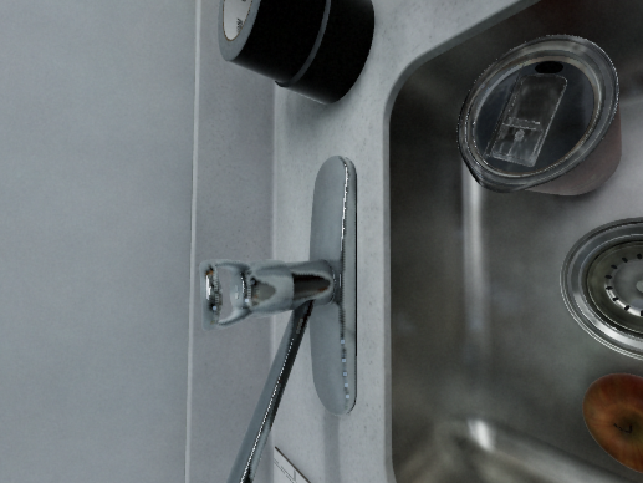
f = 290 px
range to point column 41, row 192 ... 31 centimetres.
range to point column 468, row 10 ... 17 centimetres.
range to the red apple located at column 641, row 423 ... 17 centimetres.
